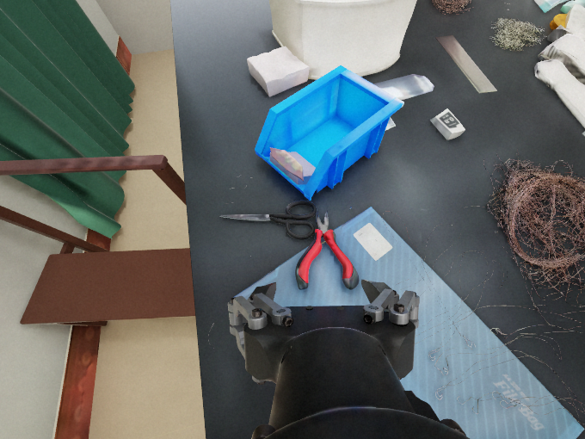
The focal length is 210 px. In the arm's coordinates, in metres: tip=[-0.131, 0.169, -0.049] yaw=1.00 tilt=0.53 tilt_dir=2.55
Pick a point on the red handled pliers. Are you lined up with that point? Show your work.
Red handled pliers: at (300, 273)
Where the gripper would land: (317, 290)
Offset right in the picture ≈ -0.020 m
Offset up in the picture ≈ 0.020 m
Picture right, in the arm's axes = (cos(yaw), sin(yaw)) = (cos(1.00), sin(1.00)) = (0.540, 0.841)
Picture up, in the arm's axes = (-sin(yaw), cos(yaw)) = (-0.841, 0.540)
Move = offset right × picture right + offset up × picture up = -0.020 × (0.540, 0.841) + 0.020 × (-0.841, 0.540) = (-0.028, -0.006) m
Goal = tip + move = (-0.131, 0.169) + (-0.028, -0.006) = (-0.159, 0.163) m
Distance to move = √((-0.028)² + (-0.006)²) = 0.029 m
Lined up (within 0.02 m)? 0.029 ≥ 0.02, so no
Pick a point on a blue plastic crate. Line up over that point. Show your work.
Blue plastic crate: at (342, 128)
Where the gripper would land: (317, 290)
Offset right in the picture ≈ 0.062 m
Offset up in the picture ≈ 0.290 m
Picture right, in the arm's axes = (cos(yaw), sin(yaw)) = (cos(1.00), sin(1.00)) = (0.540, 0.841)
Picture up, in the arm's axes = (-sin(yaw), cos(yaw)) = (-0.841, 0.540)
Move = offset right × picture right + offset up × picture up = 0.062 × (0.540, 0.841) + 0.290 × (-0.841, 0.540) = (-0.210, 0.209) m
Goal = tip + move = (-0.131, 0.169) + (-0.210, 0.209) = (-0.341, 0.378) m
Distance to move = √((-0.210)² + 0.209²) = 0.296 m
Lined up already (within 0.02 m)? 0.296 ≥ 0.02, so no
